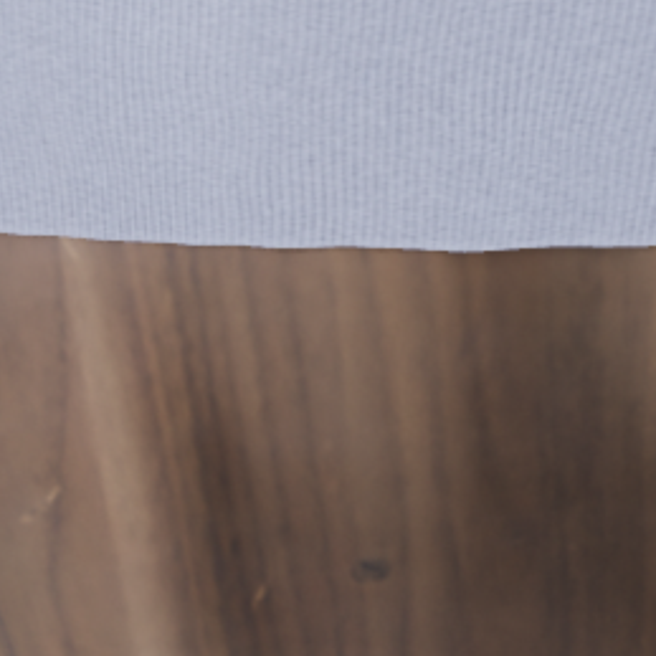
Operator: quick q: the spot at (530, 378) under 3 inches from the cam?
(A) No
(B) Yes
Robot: (A)
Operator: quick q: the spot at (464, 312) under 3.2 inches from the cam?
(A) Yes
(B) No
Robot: (B)
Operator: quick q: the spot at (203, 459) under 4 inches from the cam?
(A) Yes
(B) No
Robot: (B)
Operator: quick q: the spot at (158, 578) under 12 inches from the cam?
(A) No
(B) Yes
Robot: (B)
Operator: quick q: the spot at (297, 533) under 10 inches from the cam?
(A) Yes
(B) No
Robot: (A)
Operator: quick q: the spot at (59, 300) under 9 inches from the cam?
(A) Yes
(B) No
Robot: (A)
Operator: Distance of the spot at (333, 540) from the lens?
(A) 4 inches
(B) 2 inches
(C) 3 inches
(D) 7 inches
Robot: (D)
